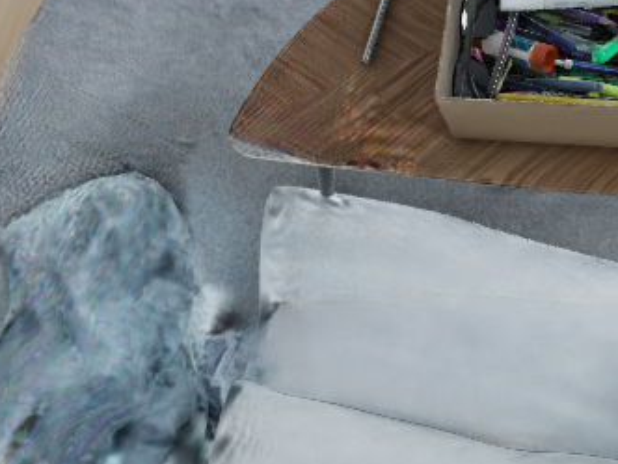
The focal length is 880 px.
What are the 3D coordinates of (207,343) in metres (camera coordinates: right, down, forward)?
(-0.165, 0.182, 1.477)

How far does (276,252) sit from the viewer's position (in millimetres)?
1334

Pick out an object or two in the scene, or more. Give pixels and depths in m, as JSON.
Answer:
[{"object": "glue stick", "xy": [546, 60], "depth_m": 0.872}]

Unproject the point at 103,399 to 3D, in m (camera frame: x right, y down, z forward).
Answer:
(-0.316, 0.257, 1.409)

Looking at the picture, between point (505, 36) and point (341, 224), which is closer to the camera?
point (505, 36)

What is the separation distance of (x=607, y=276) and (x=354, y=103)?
442 mm

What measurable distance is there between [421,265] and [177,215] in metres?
0.512

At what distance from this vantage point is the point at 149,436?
1417 mm

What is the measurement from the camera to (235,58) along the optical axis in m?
1.603

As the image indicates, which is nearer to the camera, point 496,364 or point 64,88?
point 496,364

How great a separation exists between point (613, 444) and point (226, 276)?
68.6cm

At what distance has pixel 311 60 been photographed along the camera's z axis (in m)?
1.006

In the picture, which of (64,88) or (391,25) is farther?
(64,88)

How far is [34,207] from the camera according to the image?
1.661 m

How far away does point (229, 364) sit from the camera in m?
1.455

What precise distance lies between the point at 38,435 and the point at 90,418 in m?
0.100

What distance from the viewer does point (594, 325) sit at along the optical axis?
1.124 m

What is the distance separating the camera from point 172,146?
1600 millimetres
